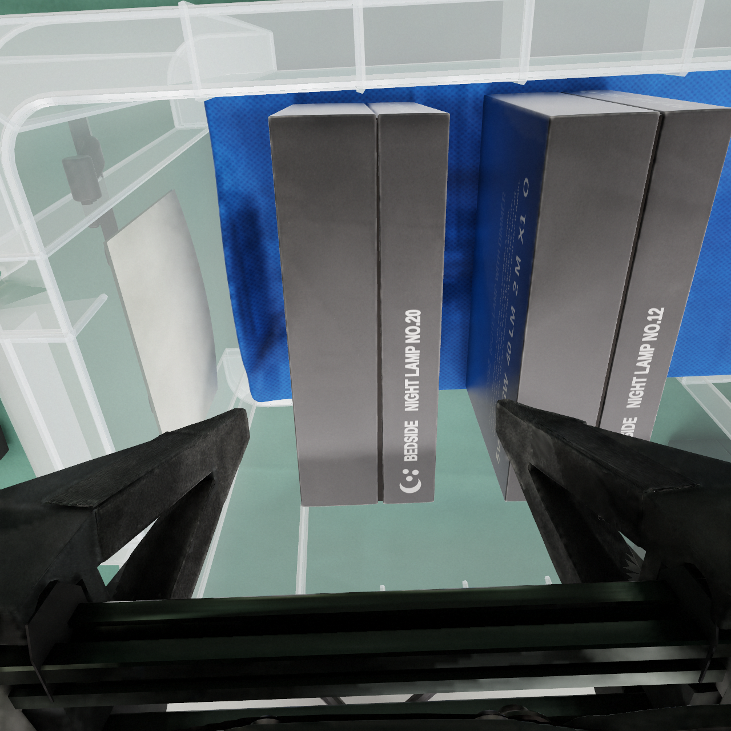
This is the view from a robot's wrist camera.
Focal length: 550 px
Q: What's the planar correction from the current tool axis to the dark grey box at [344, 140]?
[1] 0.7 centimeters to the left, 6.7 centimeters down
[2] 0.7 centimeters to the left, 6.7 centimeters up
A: 2
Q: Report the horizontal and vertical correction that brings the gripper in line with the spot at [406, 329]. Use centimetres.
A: 1.3 centimeters to the right, 0.9 centimeters up
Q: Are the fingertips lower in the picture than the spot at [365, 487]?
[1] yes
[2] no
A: 2
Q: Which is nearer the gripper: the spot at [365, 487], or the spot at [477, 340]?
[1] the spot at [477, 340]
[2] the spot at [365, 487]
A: 2
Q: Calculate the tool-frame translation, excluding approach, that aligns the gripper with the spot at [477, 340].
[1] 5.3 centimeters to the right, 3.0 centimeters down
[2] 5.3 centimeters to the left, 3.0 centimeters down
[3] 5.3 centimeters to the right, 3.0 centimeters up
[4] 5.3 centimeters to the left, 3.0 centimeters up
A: 1
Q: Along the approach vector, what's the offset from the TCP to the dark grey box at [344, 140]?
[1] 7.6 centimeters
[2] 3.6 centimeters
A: 2
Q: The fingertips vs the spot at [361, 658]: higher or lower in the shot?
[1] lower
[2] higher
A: 2
